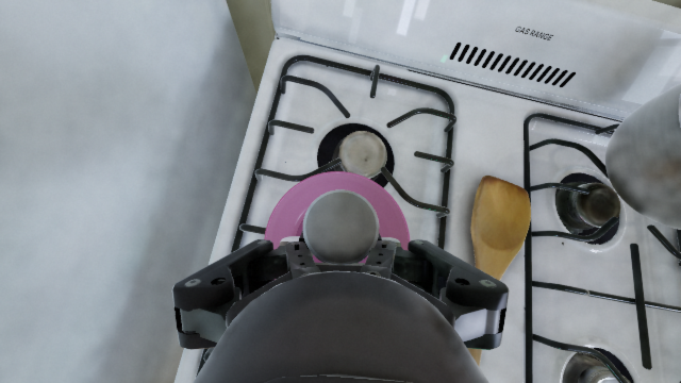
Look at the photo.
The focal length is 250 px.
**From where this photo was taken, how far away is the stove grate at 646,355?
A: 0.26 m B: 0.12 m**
A: 0.26 m

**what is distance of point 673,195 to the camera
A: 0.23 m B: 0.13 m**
A: 0.23 m

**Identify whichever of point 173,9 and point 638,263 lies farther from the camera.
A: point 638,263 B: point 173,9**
A: point 638,263

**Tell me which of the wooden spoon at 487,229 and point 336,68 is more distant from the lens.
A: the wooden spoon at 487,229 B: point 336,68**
B: point 336,68

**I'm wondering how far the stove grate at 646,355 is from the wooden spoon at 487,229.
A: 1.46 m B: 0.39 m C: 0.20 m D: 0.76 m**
C: 0.20 m

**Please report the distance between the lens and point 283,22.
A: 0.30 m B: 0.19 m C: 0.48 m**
A: 0.30 m

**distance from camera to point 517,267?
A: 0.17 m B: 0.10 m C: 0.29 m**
C: 0.29 m

